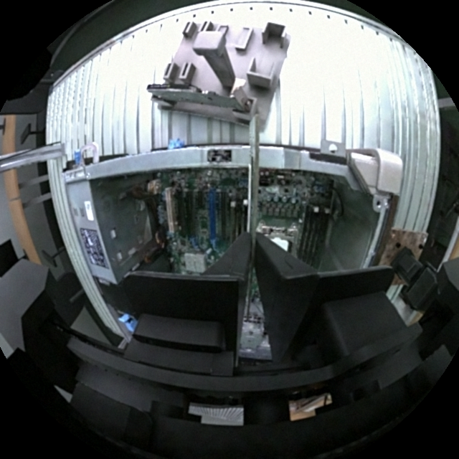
Taken left-right from the claw, the expansion card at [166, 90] is located 10.8 centimetres left.
In the gripper's forward direction, the gap from the tips to the expansion card measures 15.8 centimetres.
